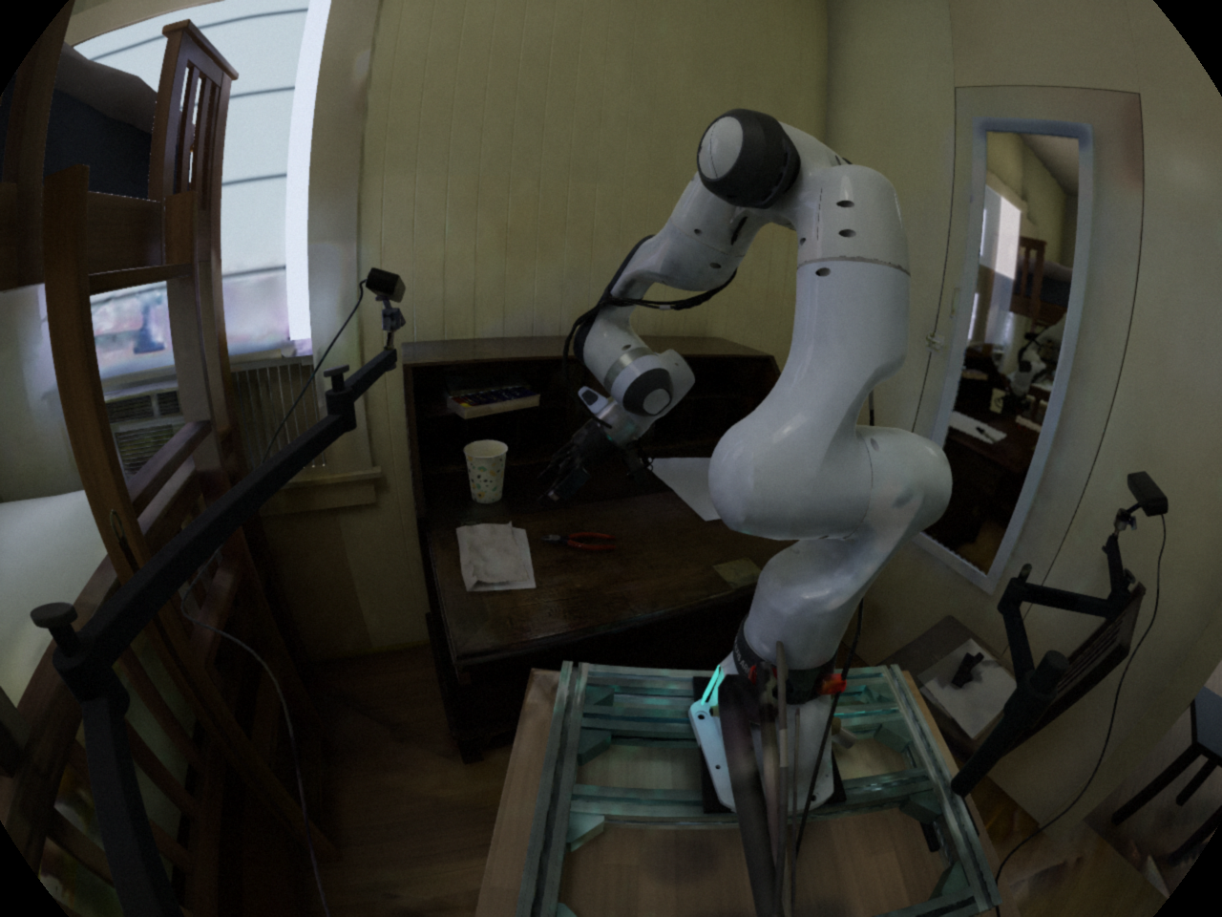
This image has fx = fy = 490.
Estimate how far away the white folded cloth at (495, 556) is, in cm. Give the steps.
Real size ~ 12.1 cm
Edge pixels: (460, 561), (529, 553)
Size in pixels = sqrt((529 - 460)**2 + (561 - 553)**2) = 69 px
Distance from the camera = focal length * real size / size in pixels = 490 * 12.1 / 69 = 85.9 cm
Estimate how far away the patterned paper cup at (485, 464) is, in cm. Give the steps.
Real size ~ 13.0 cm
Edge pixels: (485, 440), (485, 503)
Size in pixels = 503 - 440 = 63 px
Distance from the camera = focal length * real size / size in pixels = 490 * 13.0 / 63 = 101.1 cm
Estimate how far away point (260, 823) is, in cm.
65.2
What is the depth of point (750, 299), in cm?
159.4
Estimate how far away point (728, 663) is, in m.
0.522
